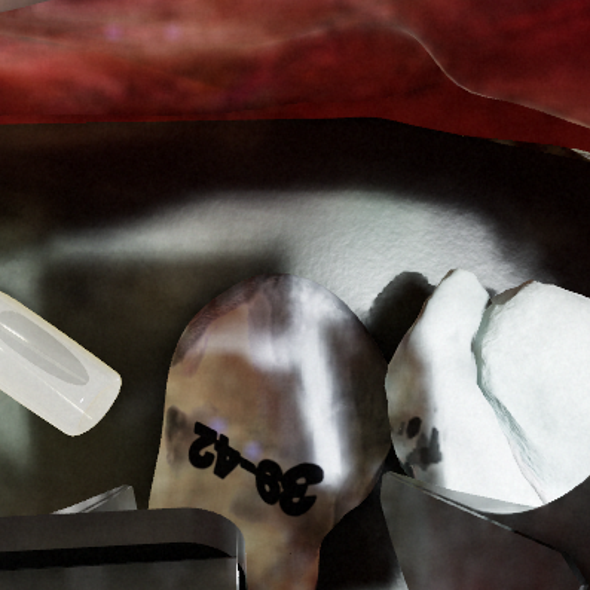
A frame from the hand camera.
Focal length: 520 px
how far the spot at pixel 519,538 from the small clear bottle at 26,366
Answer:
about 162 millimeters
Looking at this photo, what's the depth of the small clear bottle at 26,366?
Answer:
about 180 millimeters
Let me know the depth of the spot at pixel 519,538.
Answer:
about 83 millimeters
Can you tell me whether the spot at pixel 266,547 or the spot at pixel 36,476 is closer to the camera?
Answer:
the spot at pixel 266,547
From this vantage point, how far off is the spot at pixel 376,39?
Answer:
about 186 millimeters
